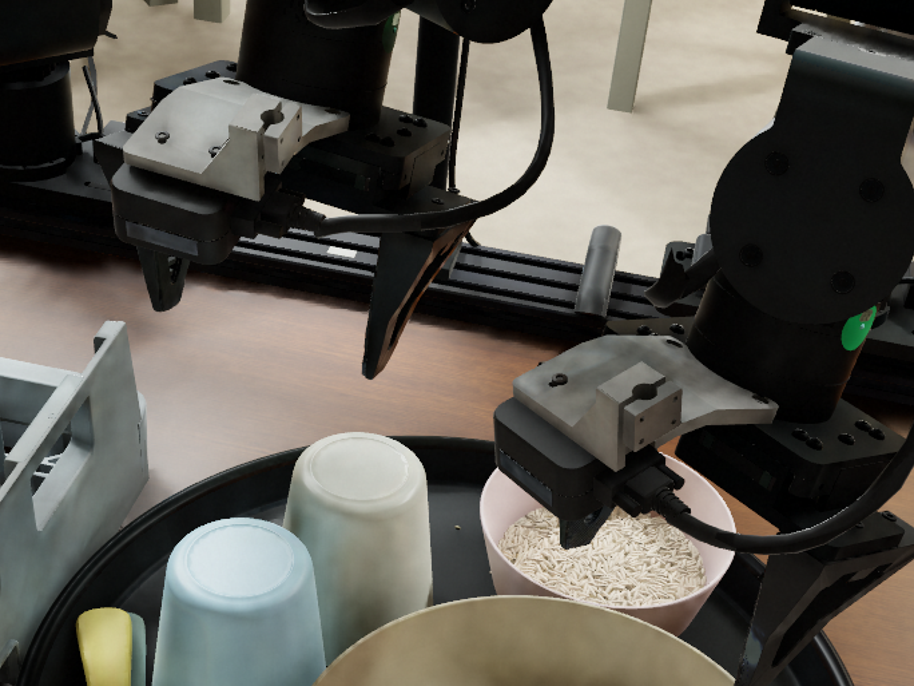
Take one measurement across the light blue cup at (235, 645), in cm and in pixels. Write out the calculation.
Real size ≈ 6.8 cm
Edges: (157, 636), (324, 656)
Size in pixels = sqrt((324 - 157)^2 + (656 - 636)^2) = 168 px
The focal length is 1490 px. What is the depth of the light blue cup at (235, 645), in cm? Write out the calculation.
Distance = focal length * real size / size in pixels = 1490 * 6.8 / 168 = 60.3 cm
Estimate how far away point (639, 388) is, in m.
0.45
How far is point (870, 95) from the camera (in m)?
0.39
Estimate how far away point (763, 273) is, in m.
0.42
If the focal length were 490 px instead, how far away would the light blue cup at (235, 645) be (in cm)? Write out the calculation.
Distance = focal length * real size / size in pixels = 490 * 6.8 / 168 = 19.8 cm
